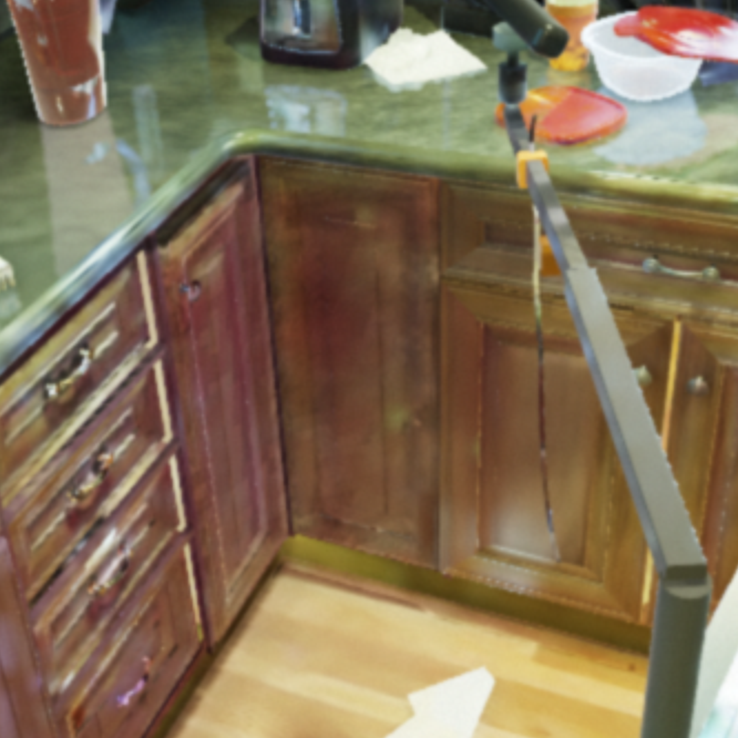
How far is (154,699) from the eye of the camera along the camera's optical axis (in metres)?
1.94

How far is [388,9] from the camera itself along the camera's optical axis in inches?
79.84

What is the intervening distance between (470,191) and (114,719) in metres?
0.91

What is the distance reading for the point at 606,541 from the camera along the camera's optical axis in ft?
6.57

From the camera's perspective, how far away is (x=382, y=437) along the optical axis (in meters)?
2.07

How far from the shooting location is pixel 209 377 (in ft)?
6.10

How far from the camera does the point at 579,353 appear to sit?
1820mm

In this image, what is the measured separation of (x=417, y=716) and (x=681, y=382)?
2.308ft

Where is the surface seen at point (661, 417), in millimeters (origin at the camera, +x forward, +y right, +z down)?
(1824, 412, 68)

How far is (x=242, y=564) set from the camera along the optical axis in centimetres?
211.9

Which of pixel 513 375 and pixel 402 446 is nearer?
pixel 513 375

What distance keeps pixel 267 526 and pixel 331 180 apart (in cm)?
67.1

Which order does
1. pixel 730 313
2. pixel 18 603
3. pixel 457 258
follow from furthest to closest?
pixel 457 258 → pixel 730 313 → pixel 18 603

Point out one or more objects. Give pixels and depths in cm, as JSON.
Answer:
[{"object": "corner door", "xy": [224, 242], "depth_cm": 181.4}, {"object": "narrow drawer", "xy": [47, 400], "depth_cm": 151.9}]

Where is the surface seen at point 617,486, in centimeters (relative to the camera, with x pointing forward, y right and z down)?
(192.1, 36.7, 17.3)

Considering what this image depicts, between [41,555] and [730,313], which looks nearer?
[41,555]

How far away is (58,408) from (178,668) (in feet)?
2.06

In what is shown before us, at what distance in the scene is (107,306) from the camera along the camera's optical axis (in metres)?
1.60
